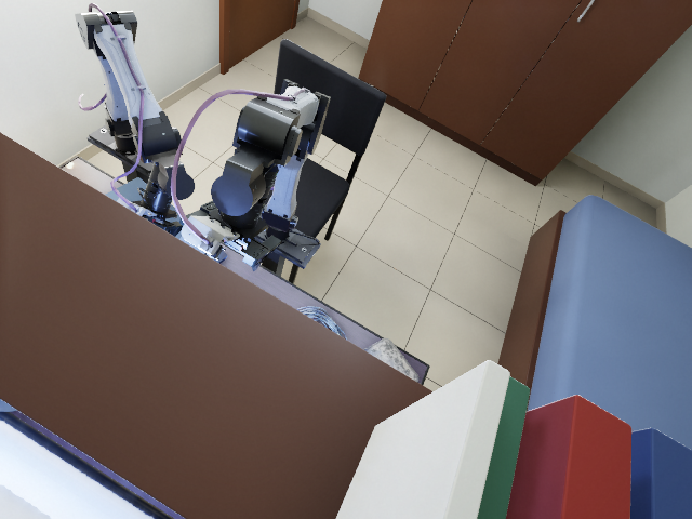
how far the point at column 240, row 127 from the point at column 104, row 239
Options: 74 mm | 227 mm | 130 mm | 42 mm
227 mm

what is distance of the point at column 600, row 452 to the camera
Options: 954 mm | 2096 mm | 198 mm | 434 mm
198 mm

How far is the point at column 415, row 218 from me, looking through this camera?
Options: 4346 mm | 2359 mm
2359 mm

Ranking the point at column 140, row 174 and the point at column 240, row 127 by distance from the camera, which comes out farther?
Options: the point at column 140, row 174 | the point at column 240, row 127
the point at column 140, row 174

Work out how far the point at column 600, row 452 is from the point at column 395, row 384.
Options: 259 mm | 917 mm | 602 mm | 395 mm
259 mm

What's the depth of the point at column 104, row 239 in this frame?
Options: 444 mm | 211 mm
444 mm

